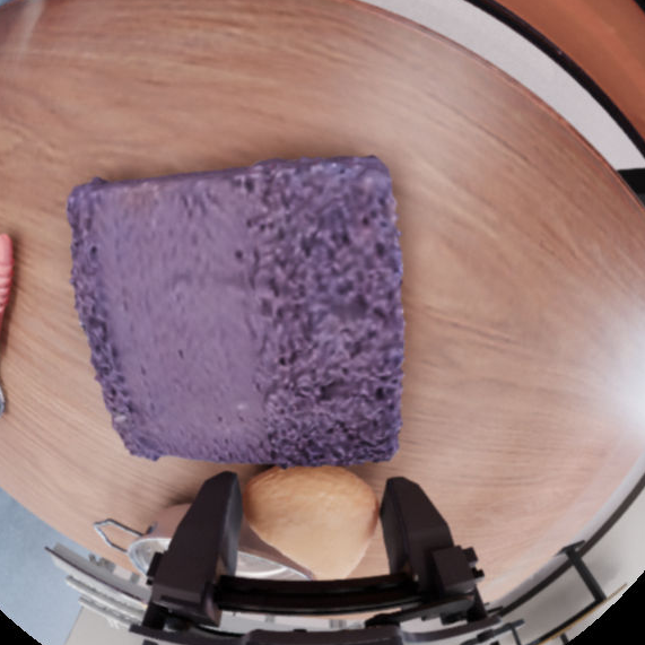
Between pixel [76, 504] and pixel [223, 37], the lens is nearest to pixel [223, 37].
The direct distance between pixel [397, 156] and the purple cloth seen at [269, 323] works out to 2.6 inches.
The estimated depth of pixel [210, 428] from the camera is 3.7 inches.
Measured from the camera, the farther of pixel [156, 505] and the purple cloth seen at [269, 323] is pixel [156, 505].
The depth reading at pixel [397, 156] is 3.4 inches.
